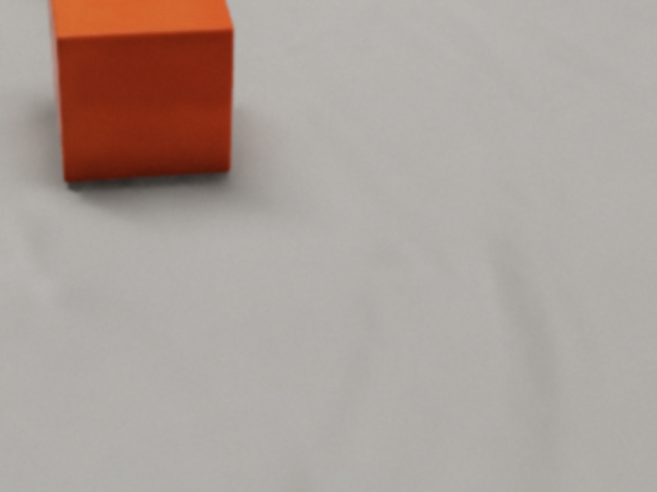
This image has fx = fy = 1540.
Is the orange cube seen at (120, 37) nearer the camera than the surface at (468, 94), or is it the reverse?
the orange cube seen at (120, 37)
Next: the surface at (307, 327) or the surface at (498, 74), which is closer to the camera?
The surface at (307, 327), I think.
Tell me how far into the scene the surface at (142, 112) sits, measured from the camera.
The surface at (142, 112) sits about 47.7 centimeters away.
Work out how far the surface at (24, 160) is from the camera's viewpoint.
50.1 centimeters from the camera.
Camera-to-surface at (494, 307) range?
Looks like 45.5 centimeters.
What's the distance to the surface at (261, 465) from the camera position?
Somewhere near 40.0 centimeters.
